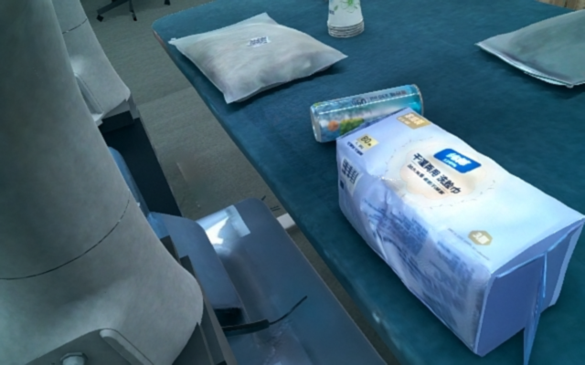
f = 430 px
(1) What distance separates the frosted plastic bag at (539, 52) from the camera? Use inches. No need to be exact.
Solution: Maybe 26 inches.
(2) What distance separates pixel (111, 91) from the camera? Use inches. No need to be exact.
Solution: Maybe 29 inches.
(3) What distance separates pixel (164, 342) from the camera? Use inches. No need to be exact.
Solution: Maybe 14 inches.
